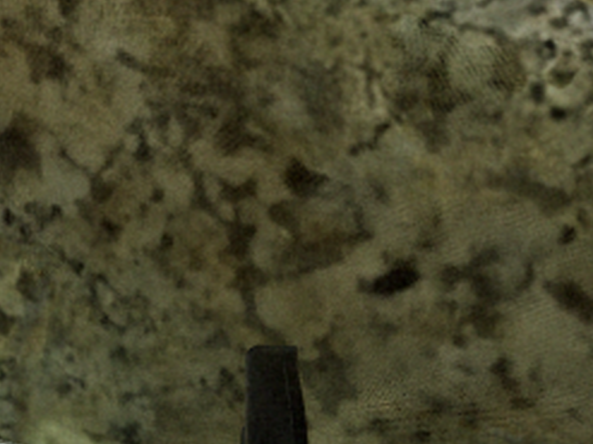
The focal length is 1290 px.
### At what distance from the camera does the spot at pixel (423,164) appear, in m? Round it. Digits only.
0.27

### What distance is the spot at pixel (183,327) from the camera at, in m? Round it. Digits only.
0.30

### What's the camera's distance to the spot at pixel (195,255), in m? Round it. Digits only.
0.30

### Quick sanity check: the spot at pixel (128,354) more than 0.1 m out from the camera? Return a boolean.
True

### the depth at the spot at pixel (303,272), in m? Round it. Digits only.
0.29

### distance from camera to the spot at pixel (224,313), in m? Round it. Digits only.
0.30

